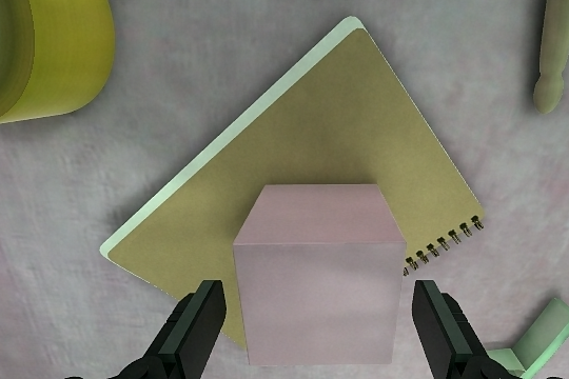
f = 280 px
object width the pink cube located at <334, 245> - 6.8 centimetres
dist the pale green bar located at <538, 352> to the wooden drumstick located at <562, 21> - 23.0 centimetres
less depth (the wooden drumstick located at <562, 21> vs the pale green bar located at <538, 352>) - the wooden drumstick
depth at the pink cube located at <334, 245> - 10.9 centimetres
